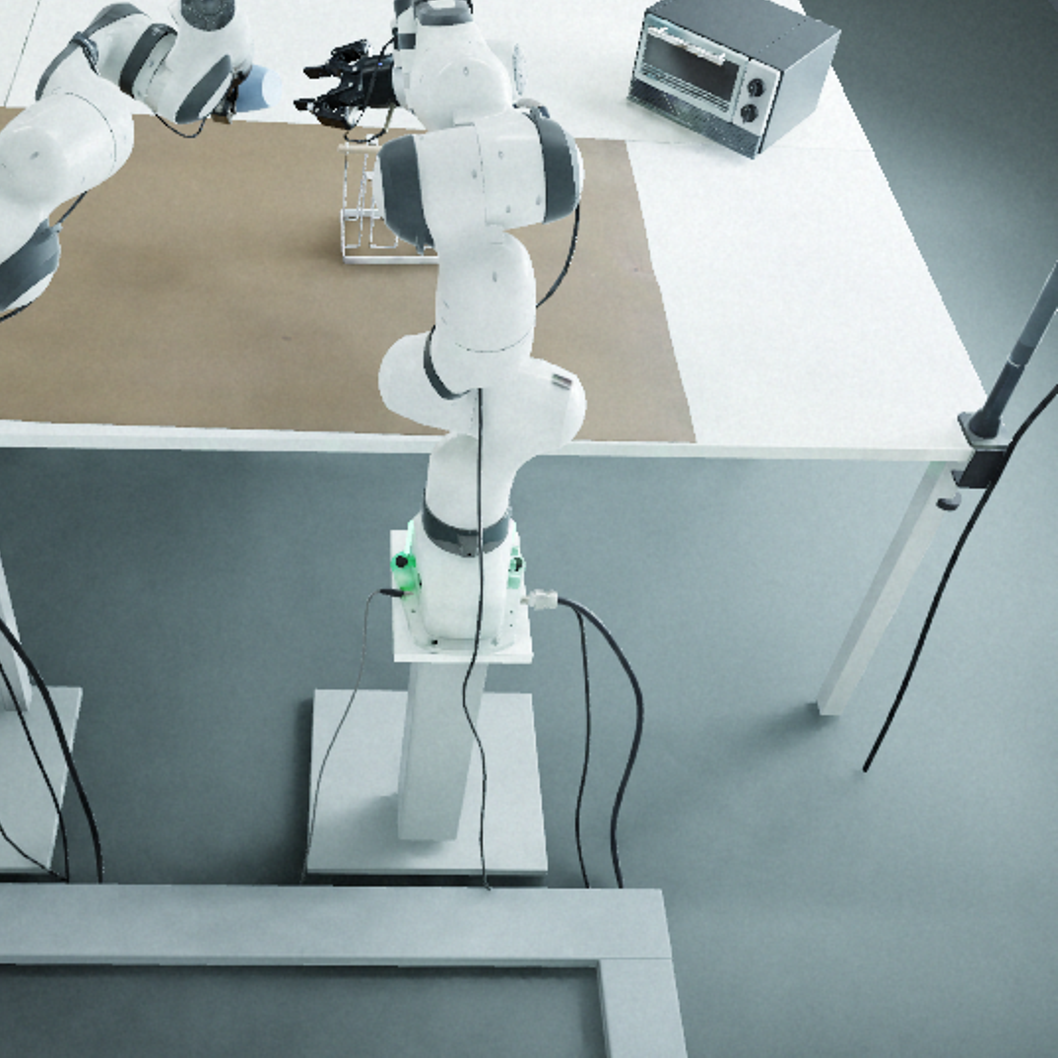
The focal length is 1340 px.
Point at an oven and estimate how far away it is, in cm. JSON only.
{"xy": [710, 60], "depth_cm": 237.7}
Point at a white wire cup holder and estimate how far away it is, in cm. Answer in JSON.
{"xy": [375, 148], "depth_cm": 209.8}
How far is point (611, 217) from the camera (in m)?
2.32
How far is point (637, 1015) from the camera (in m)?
2.07
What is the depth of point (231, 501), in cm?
278.9
